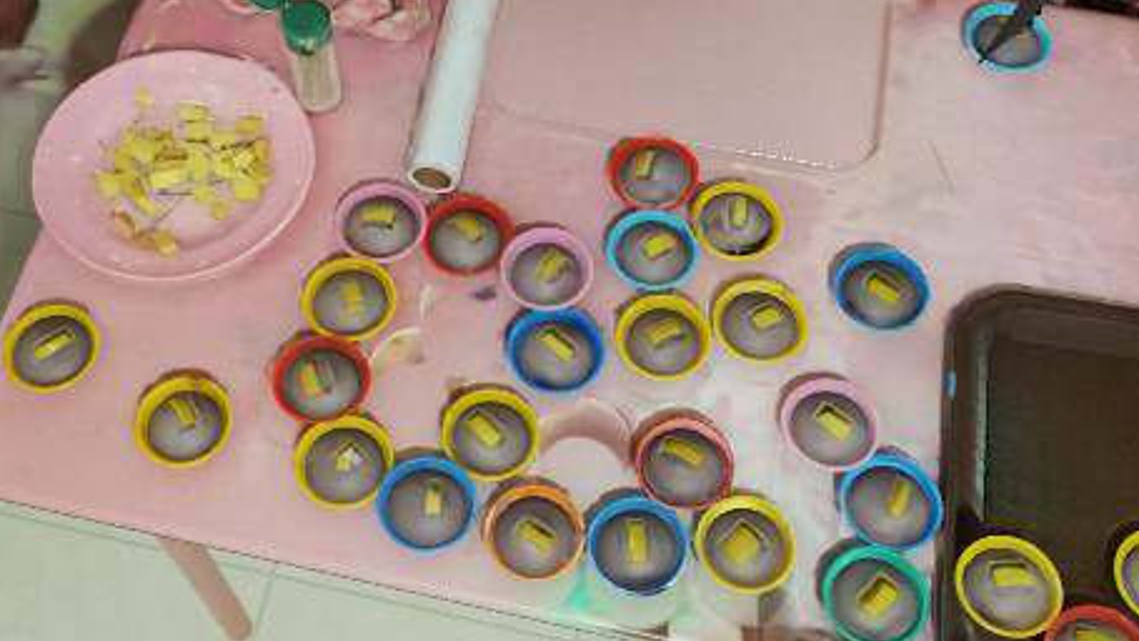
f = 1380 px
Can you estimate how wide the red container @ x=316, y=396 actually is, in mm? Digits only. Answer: 79
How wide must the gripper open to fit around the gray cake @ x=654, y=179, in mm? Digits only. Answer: 63
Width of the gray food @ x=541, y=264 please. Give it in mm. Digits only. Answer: 60
